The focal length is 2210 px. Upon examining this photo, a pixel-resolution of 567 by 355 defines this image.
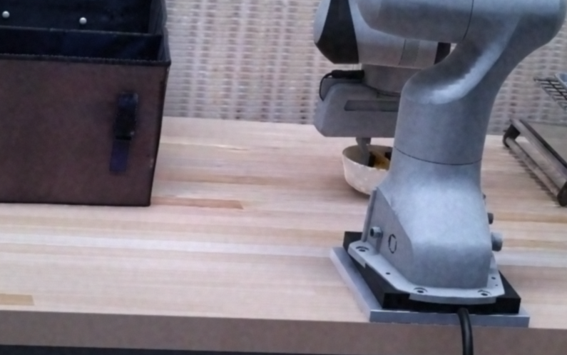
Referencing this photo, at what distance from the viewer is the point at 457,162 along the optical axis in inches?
104.78

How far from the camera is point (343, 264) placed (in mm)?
2736

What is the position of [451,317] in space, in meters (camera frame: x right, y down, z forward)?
(0.200, 0.166, 2.627)

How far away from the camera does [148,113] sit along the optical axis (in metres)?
2.839

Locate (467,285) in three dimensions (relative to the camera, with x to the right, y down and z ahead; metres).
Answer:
(0.220, 0.129, 2.633)

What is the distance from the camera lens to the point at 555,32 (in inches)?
103.99

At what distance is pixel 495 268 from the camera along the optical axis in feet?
8.926

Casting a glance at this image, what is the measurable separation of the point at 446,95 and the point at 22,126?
1.811 feet

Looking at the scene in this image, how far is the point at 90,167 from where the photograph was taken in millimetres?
2844

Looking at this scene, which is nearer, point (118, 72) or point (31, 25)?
point (118, 72)

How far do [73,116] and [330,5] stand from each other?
14.31 inches

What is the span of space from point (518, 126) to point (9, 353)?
1045mm

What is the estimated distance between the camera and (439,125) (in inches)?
104.07

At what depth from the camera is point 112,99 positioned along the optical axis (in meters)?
2.819

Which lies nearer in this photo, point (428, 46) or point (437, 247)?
point (437, 247)

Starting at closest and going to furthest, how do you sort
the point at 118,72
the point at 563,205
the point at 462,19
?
the point at 462,19, the point at 118,72, the point at 563,205

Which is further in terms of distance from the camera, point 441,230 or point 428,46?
point 428,46

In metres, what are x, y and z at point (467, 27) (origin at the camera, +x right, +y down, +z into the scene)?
(0.218, -0.177, 2.610)

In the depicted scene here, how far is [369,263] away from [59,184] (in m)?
0.435

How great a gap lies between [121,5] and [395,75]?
0.493 metres

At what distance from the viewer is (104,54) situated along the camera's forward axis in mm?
2971

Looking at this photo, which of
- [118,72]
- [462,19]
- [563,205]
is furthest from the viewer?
[563,205]

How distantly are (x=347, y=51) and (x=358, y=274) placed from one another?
32.6 cm
